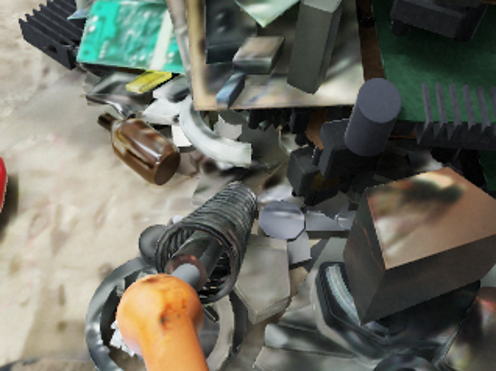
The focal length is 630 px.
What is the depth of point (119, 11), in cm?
40.9
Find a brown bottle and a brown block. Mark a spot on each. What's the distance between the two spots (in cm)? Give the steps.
Brown bottle: pixel (127, 139), depth ≈ 39.4 cm
Brown block: pixel (446, 242), depth ≈ 27.2 cm
Offset in the image plane ≈ 17.0 cm
Depth offset = 39.4 − 27.2 = 12.2 cm
Straight-line distance = √(offset in the image plane² + depth offset²) = √(17.0² + 12.2²) = 20.9 cm
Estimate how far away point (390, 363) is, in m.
0.313
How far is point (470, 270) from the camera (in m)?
0.305
